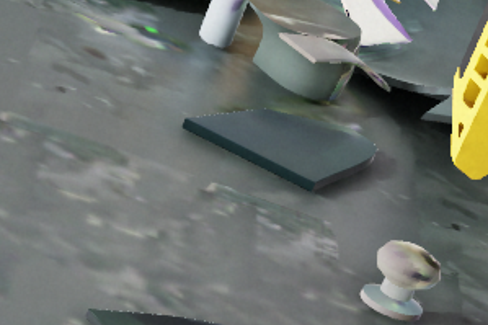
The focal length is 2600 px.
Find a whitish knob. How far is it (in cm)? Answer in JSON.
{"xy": [397, 291], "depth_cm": 102.3}
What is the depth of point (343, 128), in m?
1.165
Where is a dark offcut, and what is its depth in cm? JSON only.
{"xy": [288, 151], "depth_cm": 112.0}
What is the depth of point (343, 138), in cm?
115.5
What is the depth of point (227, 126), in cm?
112.0
